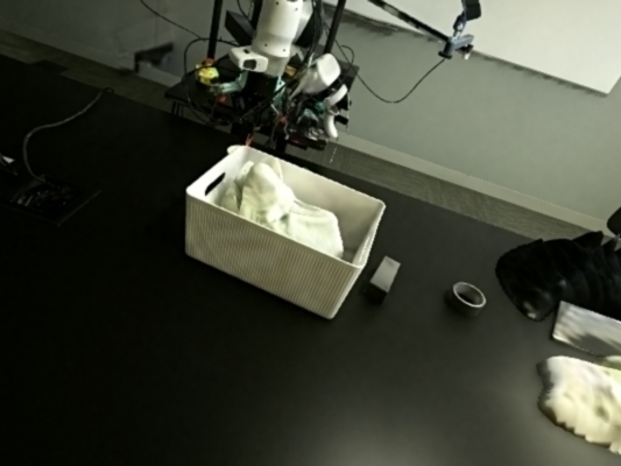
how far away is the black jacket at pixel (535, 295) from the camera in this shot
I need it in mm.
about 1154 mm

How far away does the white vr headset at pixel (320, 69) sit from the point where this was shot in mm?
about 1405 mm

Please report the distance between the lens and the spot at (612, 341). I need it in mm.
about 1120 mm

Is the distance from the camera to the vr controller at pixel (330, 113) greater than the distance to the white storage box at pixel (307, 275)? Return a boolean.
true

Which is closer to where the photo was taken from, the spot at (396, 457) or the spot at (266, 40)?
the spot at (396, 457)

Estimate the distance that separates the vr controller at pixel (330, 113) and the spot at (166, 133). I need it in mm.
about 550 mm

